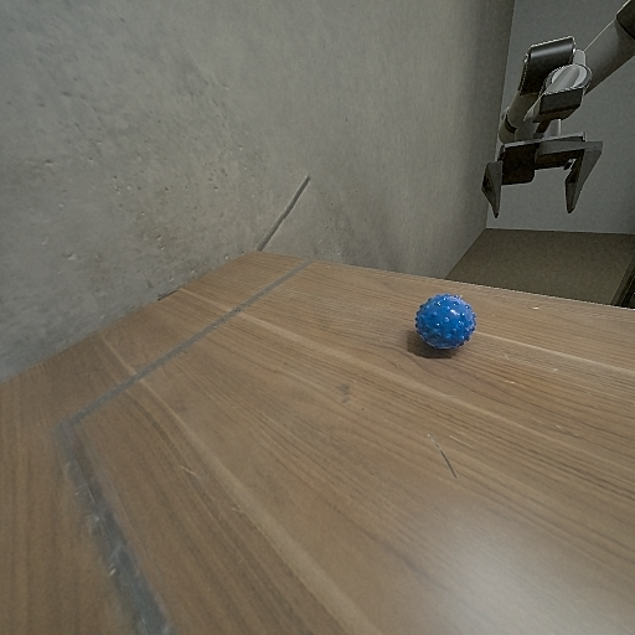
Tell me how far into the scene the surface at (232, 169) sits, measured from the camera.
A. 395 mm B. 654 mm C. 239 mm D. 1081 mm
B

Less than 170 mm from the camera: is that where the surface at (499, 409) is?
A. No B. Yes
A

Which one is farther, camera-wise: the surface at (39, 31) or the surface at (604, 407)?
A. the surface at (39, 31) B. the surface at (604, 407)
A

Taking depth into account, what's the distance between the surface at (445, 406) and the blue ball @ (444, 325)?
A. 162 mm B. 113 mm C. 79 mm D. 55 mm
C

